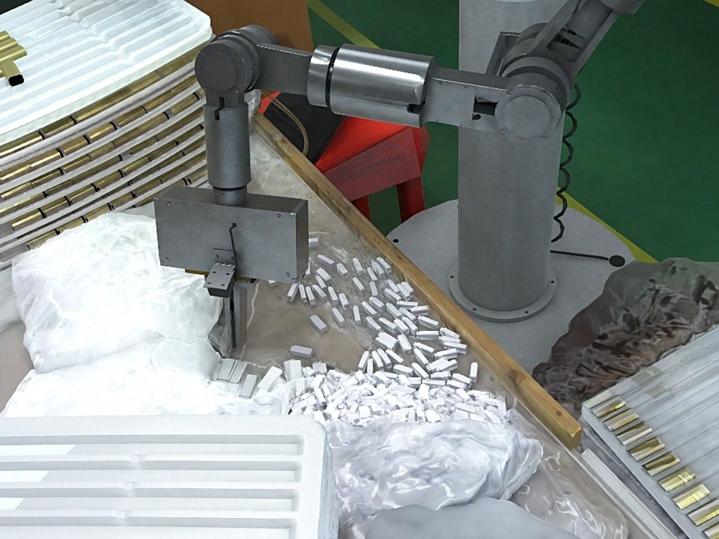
Say which is more distant from the camera: the empty tray at 145,459 or the spot at pixel 120,180.
A. the spot at pixel 120,180
B. the empty tray at 145,459

A.

From where this photo was taken, how far away is the spot at pixel 93,182?
A. 331 millimetres
B. 2150 millimetres
C. 1153 millimetres
D. 618 millimetres

C.

What depth does the camera see the spot at pixel 496,87 at?
A. 832 millimetres
B. 2905 millimetres
C. 445 millimetres
D. 1555 millimetres

A.

which is deeper the spot at pixel 105,496 or the spot at pixel 52,23
A. the spot at pixel 105,496
B. the spot at pixel 52,23

B.

What's the depth of the spot at pixel 642,111 in this frame?
A. 4754 millimetres
B. 3364 millimetres
C. 2381 millimetres
D. 1685 millimetres

C.

Depth reading at the spot at pixel 622,296?
A. 2407 millimetres
B. 1327 millimetres

B.

I'd like to know the distance between the spot at pixel 52,23 and the empty tray at 145,459.
A. 751 millimetres
B. 347 millimetres

A.

